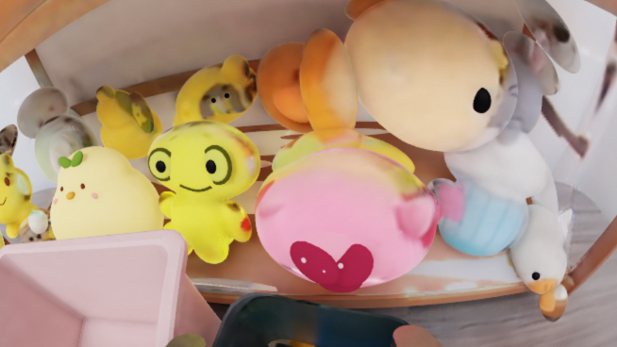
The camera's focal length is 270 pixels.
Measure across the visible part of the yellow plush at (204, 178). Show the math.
Real span ≈ 15.7 cm
Edges: (204, 120), (204, 261)
Span in the image = 261 − 120 = 141 px
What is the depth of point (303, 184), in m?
0.232
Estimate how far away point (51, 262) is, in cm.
22.7
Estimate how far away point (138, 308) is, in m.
0.304
